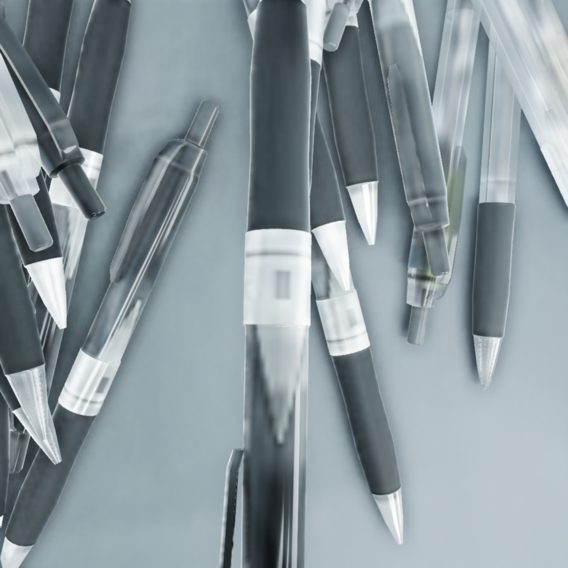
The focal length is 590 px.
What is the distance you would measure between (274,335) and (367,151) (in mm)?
75

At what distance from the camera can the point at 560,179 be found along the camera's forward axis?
0.152 metres

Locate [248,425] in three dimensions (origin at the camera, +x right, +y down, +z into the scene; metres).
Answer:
(-0.006, 0.022, 0.093)

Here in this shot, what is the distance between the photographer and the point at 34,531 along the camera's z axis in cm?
15.6

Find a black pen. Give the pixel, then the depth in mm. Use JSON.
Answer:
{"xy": [285, 420], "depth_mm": 92}

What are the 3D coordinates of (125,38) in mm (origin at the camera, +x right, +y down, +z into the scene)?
(-41, -63, 152)

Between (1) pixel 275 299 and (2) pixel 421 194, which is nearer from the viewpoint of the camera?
(1) pixel 275 299

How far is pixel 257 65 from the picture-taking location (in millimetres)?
98

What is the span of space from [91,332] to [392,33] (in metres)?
0.106

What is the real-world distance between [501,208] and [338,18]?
0.204 feet

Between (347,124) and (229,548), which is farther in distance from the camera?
(347,124)

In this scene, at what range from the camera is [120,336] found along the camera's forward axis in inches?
6.03

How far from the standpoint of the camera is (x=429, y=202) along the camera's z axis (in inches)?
5.65

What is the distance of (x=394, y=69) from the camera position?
0.142 metres

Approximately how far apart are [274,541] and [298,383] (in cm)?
2.4

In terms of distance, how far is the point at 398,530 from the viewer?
16.0 cm

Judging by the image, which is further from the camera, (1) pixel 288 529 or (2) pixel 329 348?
(2) pixel 329 348

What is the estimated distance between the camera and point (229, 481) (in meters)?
0.093
